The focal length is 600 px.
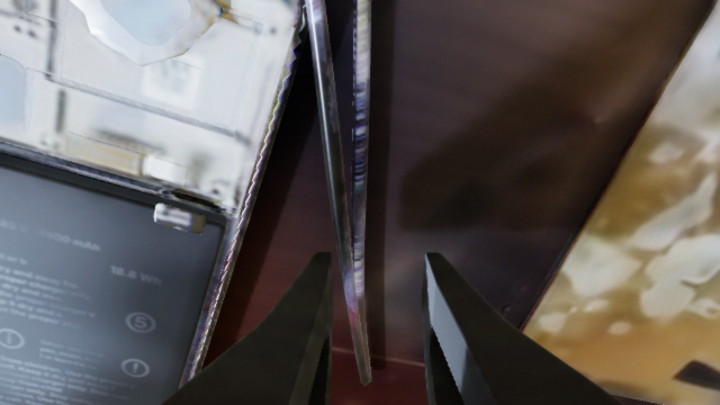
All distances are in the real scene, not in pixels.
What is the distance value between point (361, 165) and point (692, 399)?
0.12 metres

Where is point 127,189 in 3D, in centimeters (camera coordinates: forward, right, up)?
(12.1, -4.7, 0.3)

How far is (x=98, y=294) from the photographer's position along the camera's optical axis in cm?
13.2

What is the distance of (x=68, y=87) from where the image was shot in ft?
0.35

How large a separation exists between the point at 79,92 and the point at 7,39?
0.01m

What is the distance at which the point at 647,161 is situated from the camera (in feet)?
0.39

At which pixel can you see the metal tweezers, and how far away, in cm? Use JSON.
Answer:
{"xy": [351, 263], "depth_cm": 12.9}

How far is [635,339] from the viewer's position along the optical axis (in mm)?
148

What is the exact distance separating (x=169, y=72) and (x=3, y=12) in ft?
0.09

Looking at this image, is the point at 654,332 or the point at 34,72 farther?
the point at 654,332

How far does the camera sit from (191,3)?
3.79 inches

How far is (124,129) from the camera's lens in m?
0.11

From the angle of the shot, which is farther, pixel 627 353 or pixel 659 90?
pixel 627 353

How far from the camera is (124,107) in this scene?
110mm

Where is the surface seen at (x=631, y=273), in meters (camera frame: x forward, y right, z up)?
(0.136, 0.062, -0.016)

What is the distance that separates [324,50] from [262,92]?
0.02 metres

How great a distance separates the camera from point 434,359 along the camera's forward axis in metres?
0.11

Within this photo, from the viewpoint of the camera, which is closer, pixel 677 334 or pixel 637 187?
pixel 637 187
